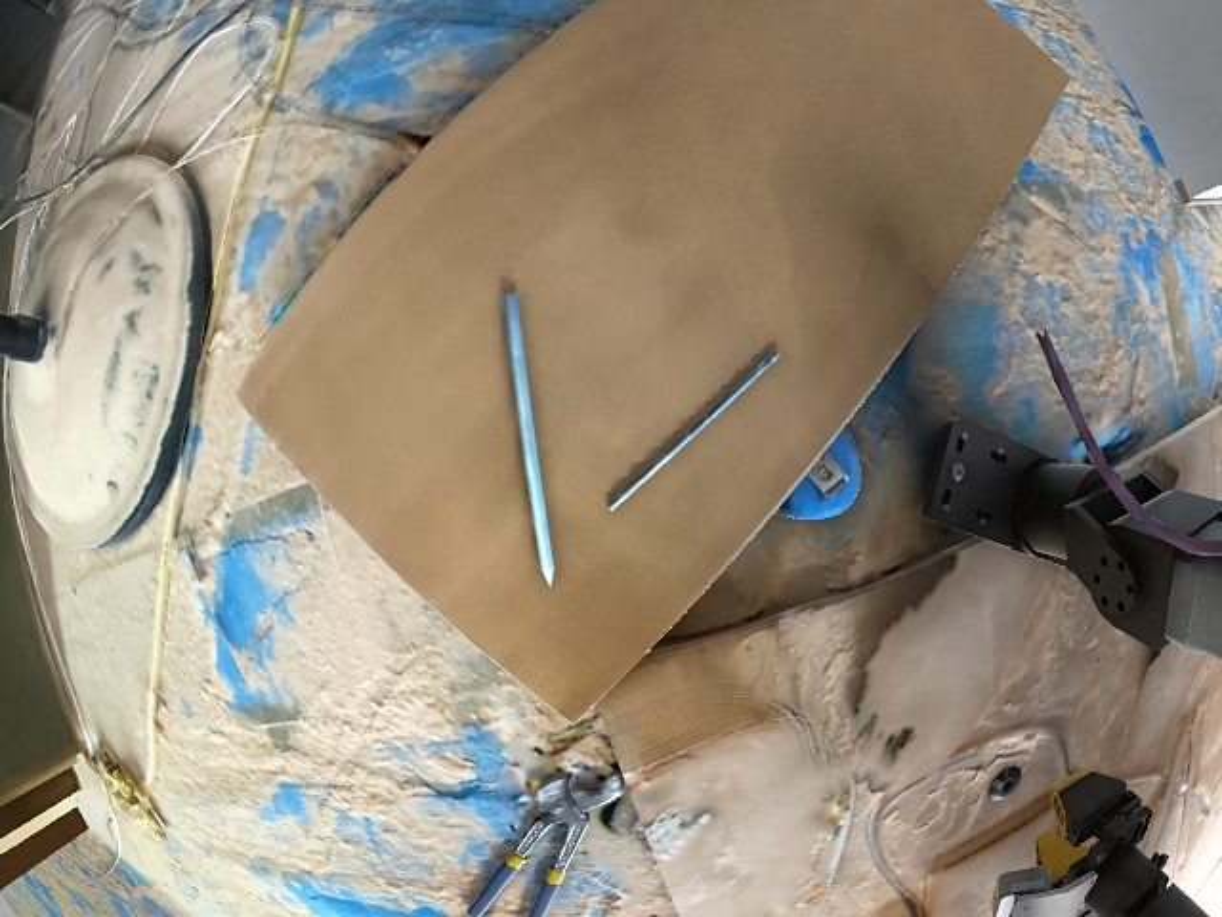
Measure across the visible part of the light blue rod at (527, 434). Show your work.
Actual size ≈ 15.6 cm
Edge pixels: (508, 292), (549, 587)
Size in pixels = √((549 − 508)² + (587 − 292)²) = 298 px
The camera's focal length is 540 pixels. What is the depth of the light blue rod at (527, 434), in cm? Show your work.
Depth = focal length × actual size ÷ size in pixels = 540 × 15.6 ÷ 298 = 28.3 cm
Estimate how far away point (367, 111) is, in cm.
33.5
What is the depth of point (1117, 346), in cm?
31.3
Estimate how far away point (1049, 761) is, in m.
0.306
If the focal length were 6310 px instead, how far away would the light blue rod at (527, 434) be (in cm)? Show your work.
Depth = focal length × actual size ÷ size in pixels = 6310 × 15.6 ÷ 298 = 330.3 cm
